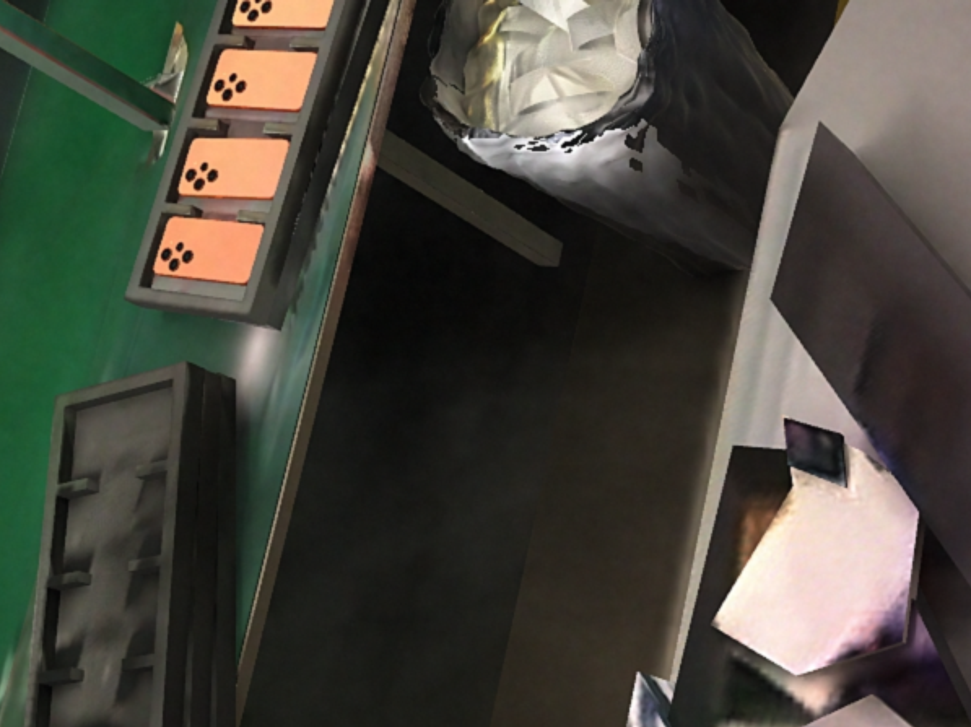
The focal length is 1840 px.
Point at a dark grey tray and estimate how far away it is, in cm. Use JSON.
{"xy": [169, 293], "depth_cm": 227.0}
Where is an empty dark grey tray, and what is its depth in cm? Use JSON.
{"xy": [93, 687], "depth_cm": 212.8}
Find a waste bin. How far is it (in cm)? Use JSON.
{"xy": [713, 104], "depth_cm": 240.8}
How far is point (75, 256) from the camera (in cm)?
248.9
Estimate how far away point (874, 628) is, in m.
1.71
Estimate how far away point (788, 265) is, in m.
1.85
